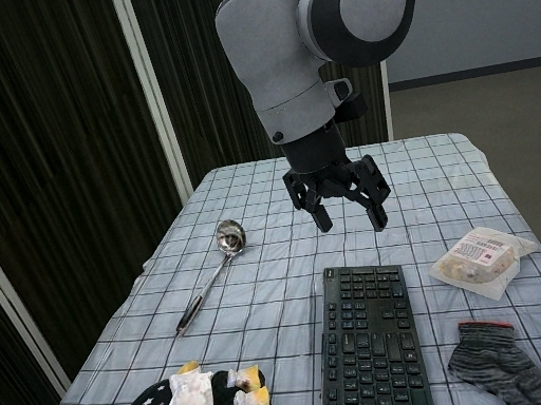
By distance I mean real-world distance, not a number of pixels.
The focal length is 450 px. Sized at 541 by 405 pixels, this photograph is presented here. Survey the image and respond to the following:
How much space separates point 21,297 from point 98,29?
792 mm

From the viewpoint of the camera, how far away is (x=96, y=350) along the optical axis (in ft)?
2.398

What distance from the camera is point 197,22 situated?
53.38 inches

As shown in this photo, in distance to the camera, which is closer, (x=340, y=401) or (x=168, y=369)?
(x=340, y=401)

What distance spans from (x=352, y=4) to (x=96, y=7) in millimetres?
947

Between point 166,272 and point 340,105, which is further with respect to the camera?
point 166,272

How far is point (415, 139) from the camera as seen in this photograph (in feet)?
3.857

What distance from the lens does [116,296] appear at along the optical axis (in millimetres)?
1426

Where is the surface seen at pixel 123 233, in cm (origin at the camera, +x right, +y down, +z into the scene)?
(-44.9, 9.5, 136.2)

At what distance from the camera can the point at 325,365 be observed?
0.574 metres

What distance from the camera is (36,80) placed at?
3.708 feet

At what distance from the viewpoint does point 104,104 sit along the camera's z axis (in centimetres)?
121.8

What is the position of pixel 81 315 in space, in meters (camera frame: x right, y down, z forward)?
(-0.590, 0.355, 1.398)

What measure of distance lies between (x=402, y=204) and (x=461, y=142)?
12.24 inches

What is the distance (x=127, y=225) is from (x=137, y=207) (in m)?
0.065

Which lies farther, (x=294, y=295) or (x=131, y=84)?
(x=131, y=84)

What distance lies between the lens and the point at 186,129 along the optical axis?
1374 millimetres
